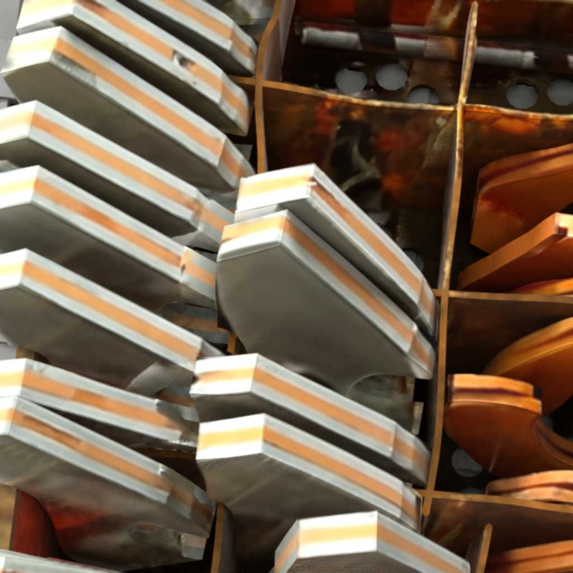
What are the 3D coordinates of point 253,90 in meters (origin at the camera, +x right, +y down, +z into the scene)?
(-0.012, -0.068, 0.785)

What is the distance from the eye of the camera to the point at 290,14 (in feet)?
2.735

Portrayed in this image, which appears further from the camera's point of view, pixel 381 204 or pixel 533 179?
pixel 381 204

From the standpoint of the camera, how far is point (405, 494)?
725 mm

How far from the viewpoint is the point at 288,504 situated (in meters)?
0.721

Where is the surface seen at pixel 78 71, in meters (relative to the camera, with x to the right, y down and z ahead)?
(-0.065, -0.067, 0.703)

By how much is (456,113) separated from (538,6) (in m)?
0.115

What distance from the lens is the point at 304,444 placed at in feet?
2.227

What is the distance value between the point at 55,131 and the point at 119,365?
0.290 feet

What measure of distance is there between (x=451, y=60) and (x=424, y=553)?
27.0 centimetres

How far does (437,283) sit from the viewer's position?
2.879ft

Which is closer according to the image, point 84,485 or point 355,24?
point 84,485

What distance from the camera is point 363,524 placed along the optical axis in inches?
25.80

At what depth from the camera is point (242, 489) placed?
71.0 cm

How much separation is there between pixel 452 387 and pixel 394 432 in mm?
39

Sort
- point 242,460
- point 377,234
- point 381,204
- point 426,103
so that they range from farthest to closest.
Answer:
point 381,204
point 426,103
point 377,234
point 242,460

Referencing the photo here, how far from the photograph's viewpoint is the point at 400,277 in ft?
2.397
